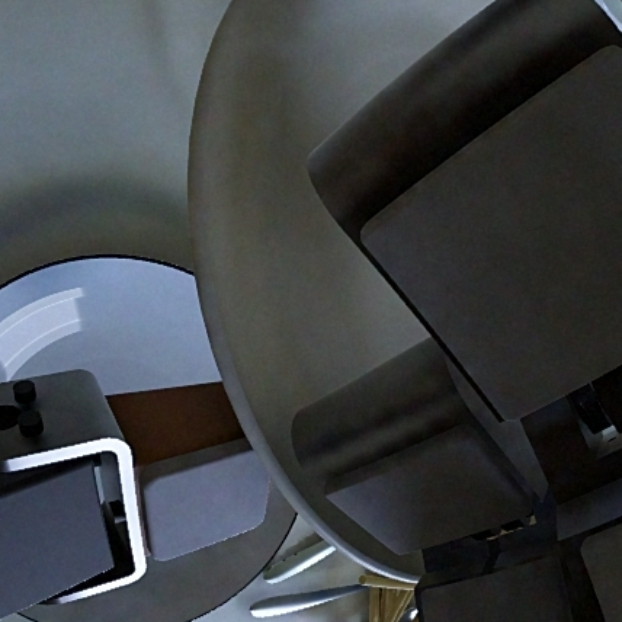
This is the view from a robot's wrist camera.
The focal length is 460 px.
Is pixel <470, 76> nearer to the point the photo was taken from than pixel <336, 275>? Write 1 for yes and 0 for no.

1

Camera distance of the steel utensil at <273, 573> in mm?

246

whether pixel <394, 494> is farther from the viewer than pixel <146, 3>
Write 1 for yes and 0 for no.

0

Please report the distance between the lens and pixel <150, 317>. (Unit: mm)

193

